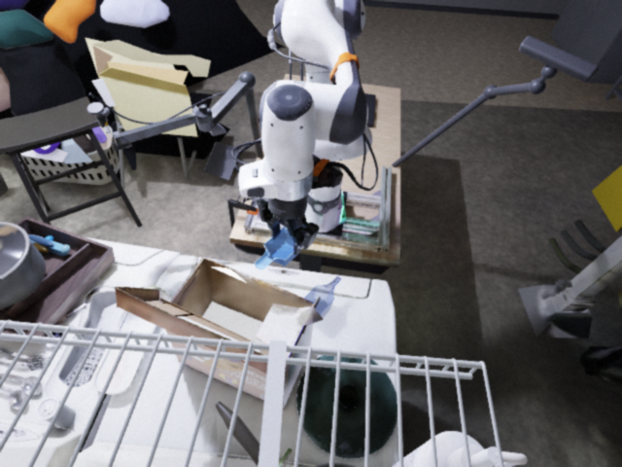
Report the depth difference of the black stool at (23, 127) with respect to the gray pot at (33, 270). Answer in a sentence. The gap is 0.87 m.
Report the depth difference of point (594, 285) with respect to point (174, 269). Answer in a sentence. The gap is 0.74 m.
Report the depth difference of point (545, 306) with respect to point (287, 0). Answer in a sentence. The gap is 1.35 m.
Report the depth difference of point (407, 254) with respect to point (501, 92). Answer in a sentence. The gap is 1.27 m.
